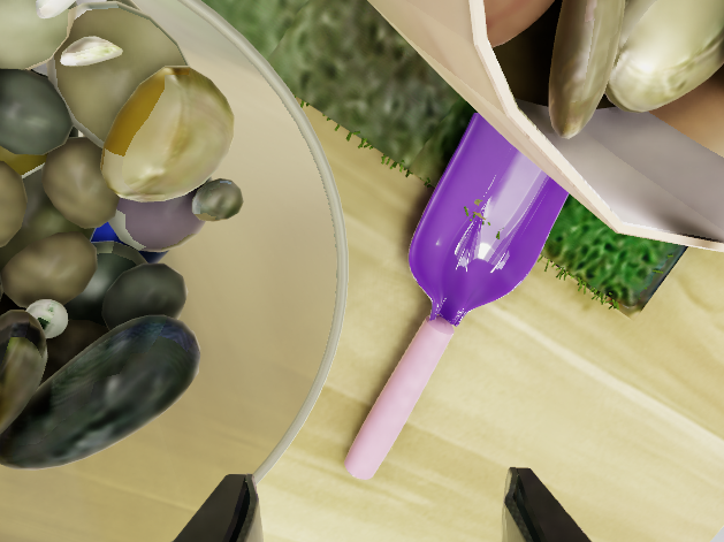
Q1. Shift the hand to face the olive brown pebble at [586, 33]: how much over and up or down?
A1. Right 0.055m, then up 0.042m

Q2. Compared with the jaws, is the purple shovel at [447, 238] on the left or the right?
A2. Right

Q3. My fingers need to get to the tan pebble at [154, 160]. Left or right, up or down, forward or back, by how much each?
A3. Left 0.064m, then up 0.009m, then forward 0.122m

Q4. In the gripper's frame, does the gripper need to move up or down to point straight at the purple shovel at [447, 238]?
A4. Down

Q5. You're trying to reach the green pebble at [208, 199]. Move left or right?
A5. Left

